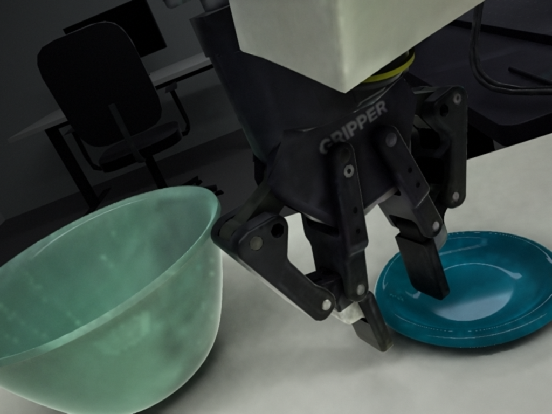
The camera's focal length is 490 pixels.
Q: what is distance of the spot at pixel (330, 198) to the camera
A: 0.203 meters
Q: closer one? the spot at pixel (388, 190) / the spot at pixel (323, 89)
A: the spot at pixel (323, 89)
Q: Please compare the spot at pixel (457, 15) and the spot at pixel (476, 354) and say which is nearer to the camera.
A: the spot at pixel (457, 15)
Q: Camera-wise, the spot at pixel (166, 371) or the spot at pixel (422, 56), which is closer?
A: the spot at pixel (166, 371)
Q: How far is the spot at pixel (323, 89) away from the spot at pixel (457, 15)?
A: 0.066 meters
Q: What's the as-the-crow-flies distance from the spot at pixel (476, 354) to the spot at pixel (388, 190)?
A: 0.093 meters
